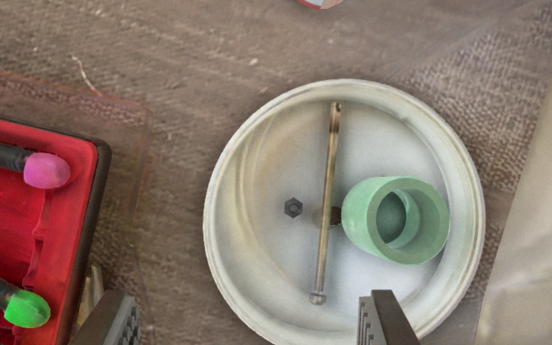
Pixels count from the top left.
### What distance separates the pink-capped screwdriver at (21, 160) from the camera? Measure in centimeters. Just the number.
19.2

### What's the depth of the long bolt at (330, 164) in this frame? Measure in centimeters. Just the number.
21.4

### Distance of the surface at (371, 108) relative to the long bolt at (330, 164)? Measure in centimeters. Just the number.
2.7

